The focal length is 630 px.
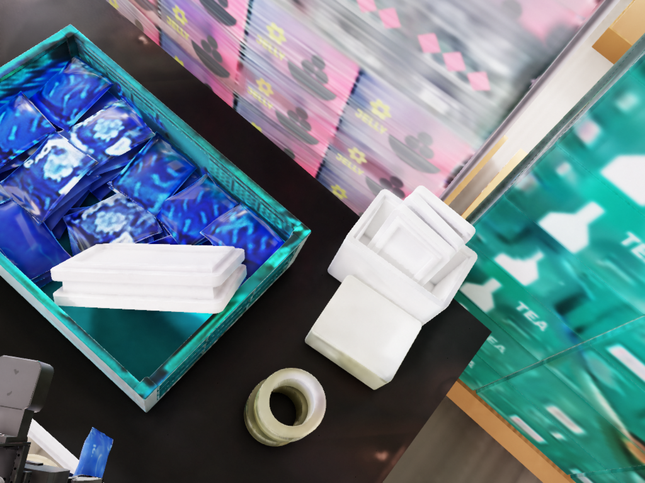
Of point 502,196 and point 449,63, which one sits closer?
point 449,63

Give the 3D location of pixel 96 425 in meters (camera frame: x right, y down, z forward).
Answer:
(-0.384, 0.314, 1.069)

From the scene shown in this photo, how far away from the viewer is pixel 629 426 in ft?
5.058

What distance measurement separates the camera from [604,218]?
1.164m

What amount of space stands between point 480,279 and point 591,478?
77.8 centimetres

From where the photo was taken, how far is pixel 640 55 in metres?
0.967

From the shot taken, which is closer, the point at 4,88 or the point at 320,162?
the point at 4,88

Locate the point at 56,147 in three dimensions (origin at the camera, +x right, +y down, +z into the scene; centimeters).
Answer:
(-47.3, -16.7, 111.7)

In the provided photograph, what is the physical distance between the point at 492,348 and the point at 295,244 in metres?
0.864

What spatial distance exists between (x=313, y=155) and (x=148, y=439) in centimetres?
73.7

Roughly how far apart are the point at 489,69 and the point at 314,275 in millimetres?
517

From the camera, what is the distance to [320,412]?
1038 millimetres

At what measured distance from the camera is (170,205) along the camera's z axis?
1.158 meters

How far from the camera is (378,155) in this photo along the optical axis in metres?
1.338

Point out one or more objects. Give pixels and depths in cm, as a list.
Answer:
- ice pack [89,463]: 76.1 cm
- tape rolls [266,440]: 107.3 cm
- white foam lids [195,258]: 105.5 cm
- low foam box [390,333]: 116.1 cm

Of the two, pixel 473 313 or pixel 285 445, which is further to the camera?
pixel 473 313

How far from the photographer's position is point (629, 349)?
1.359 metres

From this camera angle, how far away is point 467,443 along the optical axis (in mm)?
2043
